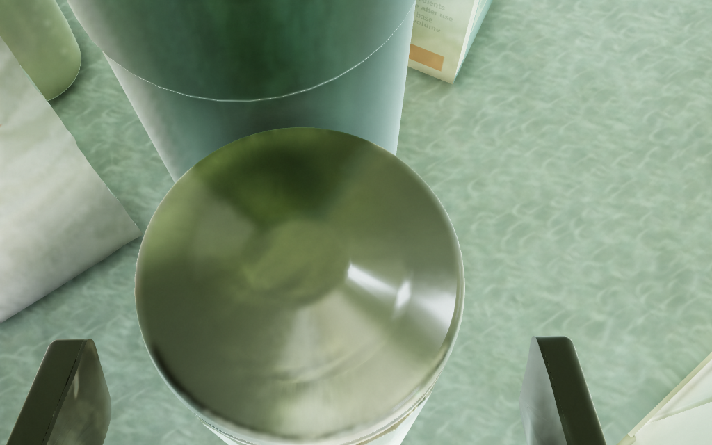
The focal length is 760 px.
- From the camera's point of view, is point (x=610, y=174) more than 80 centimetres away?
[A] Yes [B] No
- [B] No
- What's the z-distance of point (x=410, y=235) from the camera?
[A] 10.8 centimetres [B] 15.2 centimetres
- [B] 15.2 centimetres
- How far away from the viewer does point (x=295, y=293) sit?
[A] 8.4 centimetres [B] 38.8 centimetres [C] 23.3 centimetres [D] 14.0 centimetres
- [D] 14.0 centimetres
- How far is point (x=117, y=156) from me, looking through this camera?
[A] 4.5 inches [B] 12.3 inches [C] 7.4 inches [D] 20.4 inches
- [B] 12.3 inches
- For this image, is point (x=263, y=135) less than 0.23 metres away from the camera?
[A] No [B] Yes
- [B] Yes
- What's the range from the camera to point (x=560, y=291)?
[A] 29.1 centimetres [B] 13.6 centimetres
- [A] 29.1 centimetres
